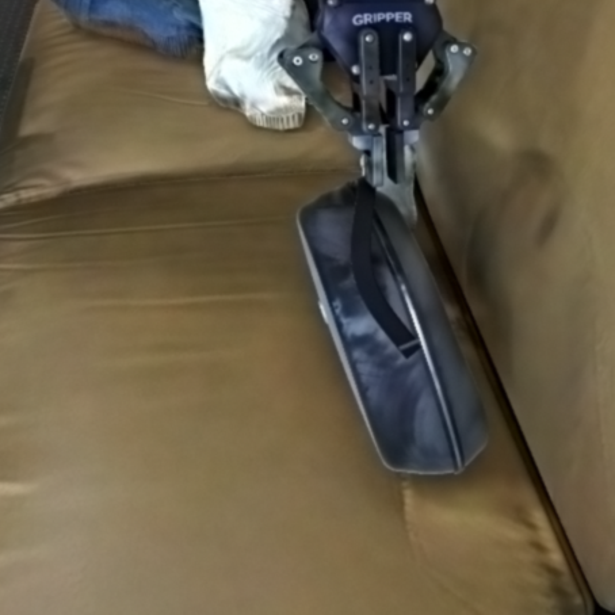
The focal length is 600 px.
How distant is the spot at column 510, row 141 from the dark zip case at column 363, row 236? Answer: The dark zip case at column 363, row 236 and the spot at column 510, row 141 are 16.7 cm apart.
75 cm — is the dark zip case at column 363, row 236 closer than that to the camera? True or false? Answer: true
Depth to the spot at column 430, row 133, please. Answer: The spot at column 430, row 133 has a depth from the camera of 63.9 cm.
What depth does the camera see the spot at column 510, row 141 at? Answer: The spot at column 510, row 141 sits 47.0 cm from the camera.
What's the as-the-crow-flies distance from the spot at column 197, row 50 to the spot at column 454, row 46? Answer: The spot at column 197, row 50 and the spot at column 454, row 46 are 66.1 cm apart.
Depth to the spot at column 480, row 508, please. Answer: The spot at column 480, row 508 lies at roughly 55.8 cm from the camera.
How far away does the spot at column 136, row 512 sit from the point where this was shot? Answer: The z-distance from the camera to the spot at column 136, row 512 is 54.1 cm.
Quick one: depth of the spot at column 454, row 46? Answer: Looking through the camera, the spot at column 454, row 46 is about 36.4 cm away.
